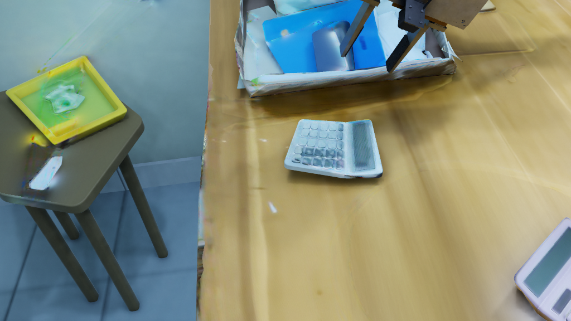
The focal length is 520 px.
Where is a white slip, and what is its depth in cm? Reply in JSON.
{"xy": [52, 167], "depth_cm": 116.0}
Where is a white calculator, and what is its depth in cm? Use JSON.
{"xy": [314, 148], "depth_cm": 71.6}
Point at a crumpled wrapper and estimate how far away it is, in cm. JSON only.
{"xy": [69, 102], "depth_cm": 130.0}
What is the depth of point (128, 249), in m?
1.621
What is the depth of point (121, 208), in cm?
175.0
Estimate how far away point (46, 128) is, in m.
1.222
